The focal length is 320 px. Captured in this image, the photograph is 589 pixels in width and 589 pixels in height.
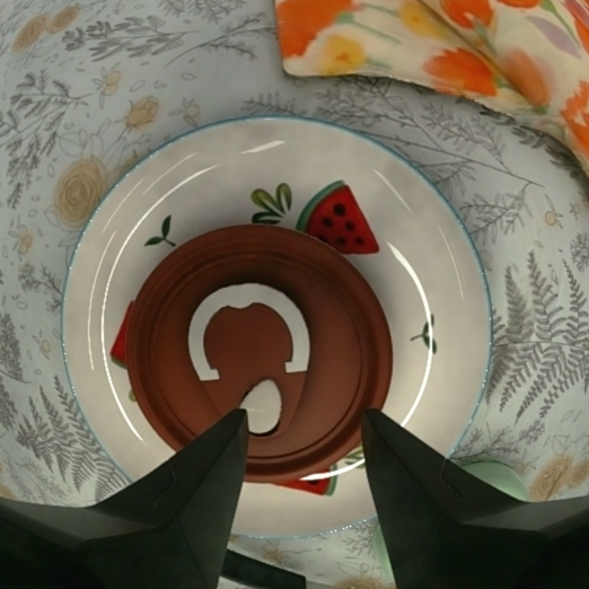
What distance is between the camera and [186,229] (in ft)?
0.45

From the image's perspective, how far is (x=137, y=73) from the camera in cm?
13.9

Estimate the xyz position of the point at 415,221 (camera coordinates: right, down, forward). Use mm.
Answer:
(52, -32, 131)

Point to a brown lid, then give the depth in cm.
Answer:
(315, 339), 12.8 cm

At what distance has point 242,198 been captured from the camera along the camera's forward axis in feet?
0.45

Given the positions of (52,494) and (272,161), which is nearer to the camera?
(272,161)

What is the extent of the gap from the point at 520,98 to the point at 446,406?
17.1cm

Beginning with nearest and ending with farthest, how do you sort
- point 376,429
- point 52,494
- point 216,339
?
point 376,429 < point 216,339 < point 52,494

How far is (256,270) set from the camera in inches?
4.96

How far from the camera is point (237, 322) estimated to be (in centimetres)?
12.2

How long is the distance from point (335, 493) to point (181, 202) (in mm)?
164

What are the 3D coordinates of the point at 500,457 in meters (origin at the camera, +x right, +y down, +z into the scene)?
(0.131, 0.102, 0.156)

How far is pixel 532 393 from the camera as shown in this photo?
151 mm

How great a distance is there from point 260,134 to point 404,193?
0.215ft

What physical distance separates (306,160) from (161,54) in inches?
4.47

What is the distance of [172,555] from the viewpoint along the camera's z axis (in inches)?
1.50

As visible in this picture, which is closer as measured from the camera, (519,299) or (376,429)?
(376,429)

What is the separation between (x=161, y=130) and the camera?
0.467ft
